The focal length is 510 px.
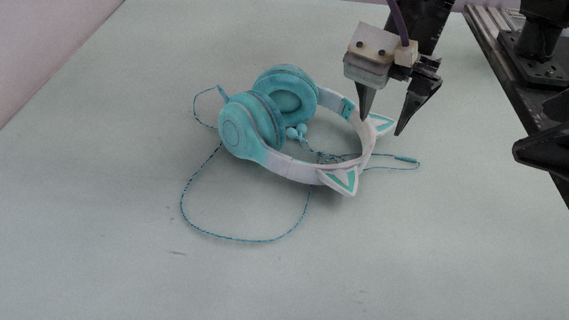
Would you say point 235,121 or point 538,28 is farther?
point 538,28

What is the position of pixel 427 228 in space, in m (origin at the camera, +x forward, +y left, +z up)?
(0.562, -0.157, -0.075)

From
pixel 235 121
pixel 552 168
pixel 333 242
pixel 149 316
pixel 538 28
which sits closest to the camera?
pixel 552 168

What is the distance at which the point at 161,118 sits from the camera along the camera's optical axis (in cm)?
69.5

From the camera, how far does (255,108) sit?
592 millimetres

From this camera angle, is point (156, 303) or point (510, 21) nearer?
point (156, 303)

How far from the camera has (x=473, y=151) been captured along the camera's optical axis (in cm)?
69.1

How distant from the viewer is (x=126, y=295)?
0.461 m

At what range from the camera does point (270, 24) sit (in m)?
0.987

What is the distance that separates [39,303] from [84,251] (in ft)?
0.215

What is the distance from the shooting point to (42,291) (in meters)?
0.457

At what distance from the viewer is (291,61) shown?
2.847ft

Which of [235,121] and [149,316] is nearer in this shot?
[149,316]

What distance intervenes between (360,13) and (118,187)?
694 mm

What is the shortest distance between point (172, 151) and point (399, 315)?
1.099 ft

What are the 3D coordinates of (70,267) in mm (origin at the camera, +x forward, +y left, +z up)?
(481, 201, -101)

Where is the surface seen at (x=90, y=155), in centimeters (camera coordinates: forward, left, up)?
(61.9, 23.4, 0.6)

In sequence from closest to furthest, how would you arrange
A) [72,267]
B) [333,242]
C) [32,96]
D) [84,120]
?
[72,267] → [333,242] → [84,120] → [32,96]

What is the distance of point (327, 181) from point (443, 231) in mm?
138

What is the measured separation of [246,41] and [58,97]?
13.41 inches

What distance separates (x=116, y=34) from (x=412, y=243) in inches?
25.09

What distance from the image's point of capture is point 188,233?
0.527 meters

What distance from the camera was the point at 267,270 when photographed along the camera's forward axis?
49.7cm
